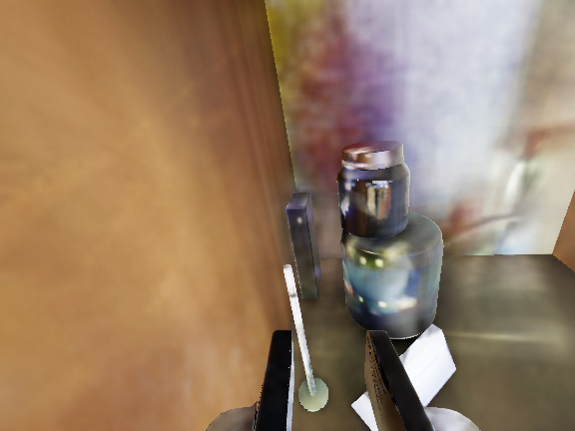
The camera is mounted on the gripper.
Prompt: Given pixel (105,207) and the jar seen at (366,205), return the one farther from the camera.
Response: the jar seen at (366,205)

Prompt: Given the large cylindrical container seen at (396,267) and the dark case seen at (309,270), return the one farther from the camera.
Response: the dark case

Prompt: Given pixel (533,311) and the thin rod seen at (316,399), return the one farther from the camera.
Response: pixel (533,311)

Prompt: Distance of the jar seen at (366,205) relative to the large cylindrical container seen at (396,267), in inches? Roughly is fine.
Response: 2 inches

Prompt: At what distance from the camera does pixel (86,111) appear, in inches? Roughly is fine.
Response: 3 inches

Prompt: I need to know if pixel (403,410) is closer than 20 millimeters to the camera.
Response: no

